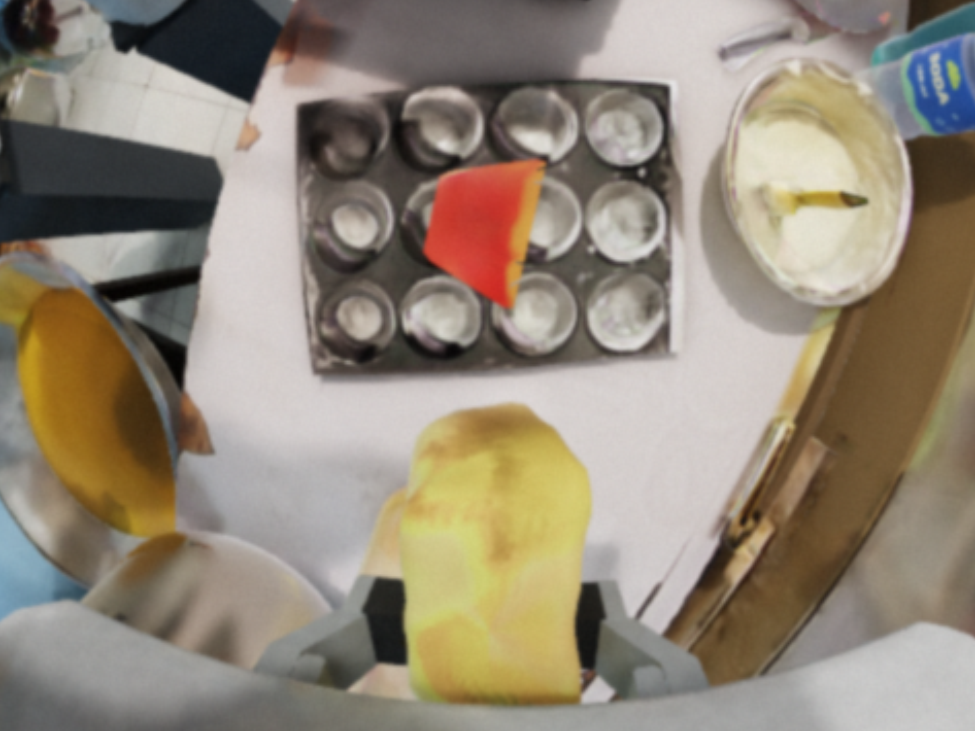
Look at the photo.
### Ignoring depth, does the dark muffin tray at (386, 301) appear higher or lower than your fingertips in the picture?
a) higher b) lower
a)

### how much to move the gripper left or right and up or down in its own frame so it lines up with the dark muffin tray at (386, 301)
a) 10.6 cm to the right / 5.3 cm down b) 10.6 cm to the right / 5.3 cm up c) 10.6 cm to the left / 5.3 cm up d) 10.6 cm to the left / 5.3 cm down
c)

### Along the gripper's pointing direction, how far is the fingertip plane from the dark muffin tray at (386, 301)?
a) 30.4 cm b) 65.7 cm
a)

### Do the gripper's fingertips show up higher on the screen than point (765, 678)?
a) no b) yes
b)

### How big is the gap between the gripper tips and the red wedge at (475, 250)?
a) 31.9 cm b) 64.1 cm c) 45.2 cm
a)

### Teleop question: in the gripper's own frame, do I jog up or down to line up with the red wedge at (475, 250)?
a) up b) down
a)

